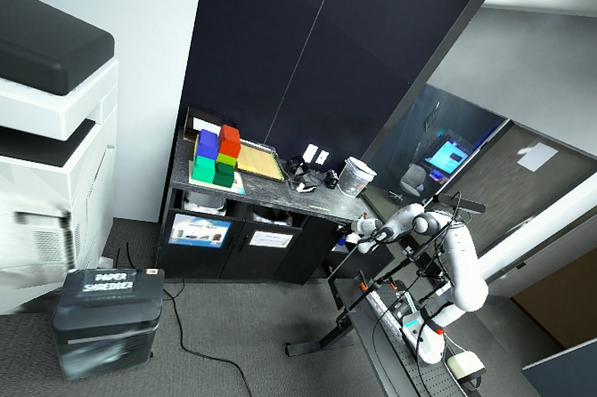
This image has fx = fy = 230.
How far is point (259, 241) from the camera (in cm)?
151.5
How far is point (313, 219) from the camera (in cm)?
153.2
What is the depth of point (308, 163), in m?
1.94
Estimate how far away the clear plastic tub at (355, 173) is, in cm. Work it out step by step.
Real span ≈ 30.7 cm
Edges: (340, 191), (364, 163)
Span in pixels = √((364 - 340)² + (191 - 163)²) = 37 px
Distance from the camera = focal length · real span / span in pixels = 230 · 30.7 / 37 = 190.8 cm
